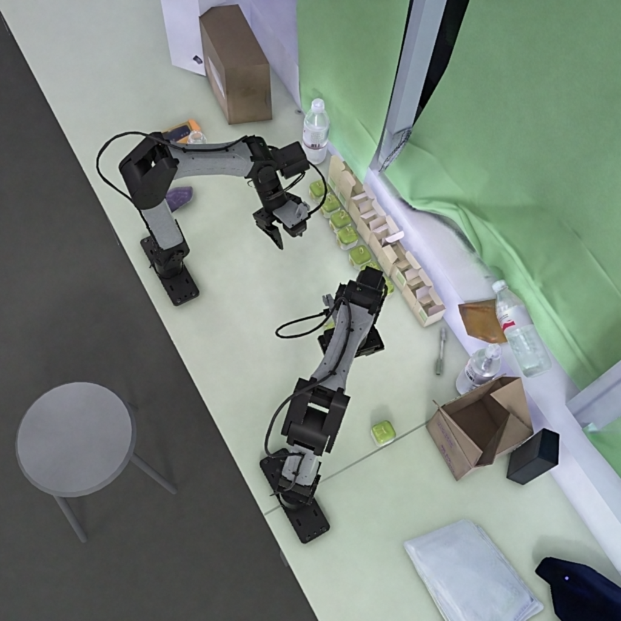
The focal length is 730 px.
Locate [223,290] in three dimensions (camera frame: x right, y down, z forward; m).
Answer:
(-0.211, -0.049, 1.771)

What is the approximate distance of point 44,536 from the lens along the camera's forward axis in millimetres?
2223

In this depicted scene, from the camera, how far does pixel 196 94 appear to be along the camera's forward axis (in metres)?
2.008

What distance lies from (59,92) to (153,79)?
25.4 centimetres

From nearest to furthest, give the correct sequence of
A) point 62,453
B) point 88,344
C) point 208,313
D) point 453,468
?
point 453,468 < point 208,313 < point 62,453 < point 88,344

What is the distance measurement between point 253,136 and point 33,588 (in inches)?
59.61

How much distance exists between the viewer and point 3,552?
86.57 inches

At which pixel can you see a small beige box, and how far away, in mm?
[365,201], 1869 mm

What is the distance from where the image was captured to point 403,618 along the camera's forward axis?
148.9cm

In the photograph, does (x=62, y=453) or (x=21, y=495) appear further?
(x=21, y=495)

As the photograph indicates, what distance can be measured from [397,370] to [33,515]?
128.2 centimetres

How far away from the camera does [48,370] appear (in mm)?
2436

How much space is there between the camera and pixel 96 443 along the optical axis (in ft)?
6.183

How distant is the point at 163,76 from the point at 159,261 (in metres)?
0.627

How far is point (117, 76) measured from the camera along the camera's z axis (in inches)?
79.54

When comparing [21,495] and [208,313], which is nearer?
[208,313]

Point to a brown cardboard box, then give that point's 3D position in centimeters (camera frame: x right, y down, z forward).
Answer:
(478, 431), at (37.9, 27.4, 165.3)

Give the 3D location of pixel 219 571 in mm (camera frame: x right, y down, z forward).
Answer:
(-274, 788, 2205)

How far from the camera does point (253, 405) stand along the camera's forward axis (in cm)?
165.7
